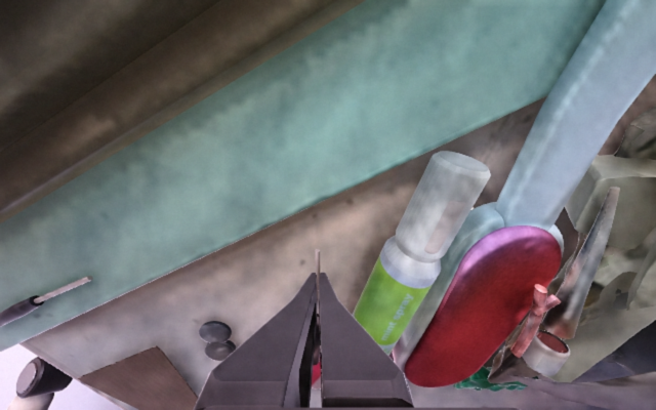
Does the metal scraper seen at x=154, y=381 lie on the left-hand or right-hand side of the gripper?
left
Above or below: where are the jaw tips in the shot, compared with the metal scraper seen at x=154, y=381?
above
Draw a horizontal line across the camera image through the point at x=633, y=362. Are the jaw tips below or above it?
above
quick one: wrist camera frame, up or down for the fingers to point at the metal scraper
down
